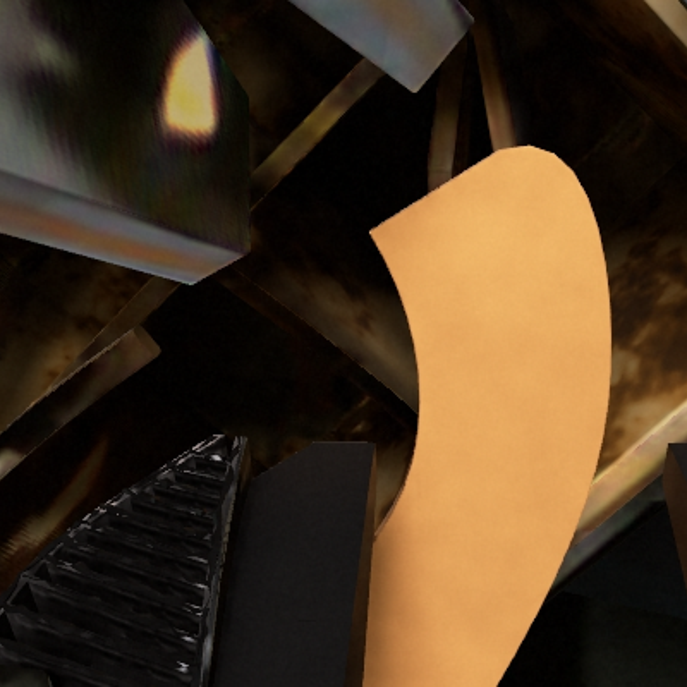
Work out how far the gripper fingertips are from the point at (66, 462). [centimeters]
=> around 11.3cm
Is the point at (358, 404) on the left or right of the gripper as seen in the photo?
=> left
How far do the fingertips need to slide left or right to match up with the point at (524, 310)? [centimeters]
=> 0.1cm to the right
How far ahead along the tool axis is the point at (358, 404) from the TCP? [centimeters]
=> around 10.3cm
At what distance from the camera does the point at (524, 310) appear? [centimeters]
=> around 14.2cm
